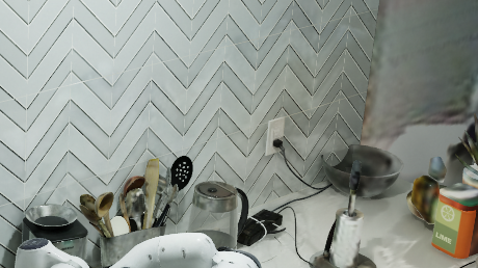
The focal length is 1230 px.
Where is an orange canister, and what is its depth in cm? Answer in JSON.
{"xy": [460, 217], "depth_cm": 373.1}
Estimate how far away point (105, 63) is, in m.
3.356
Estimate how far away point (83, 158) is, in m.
3.417
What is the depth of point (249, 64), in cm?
378.3
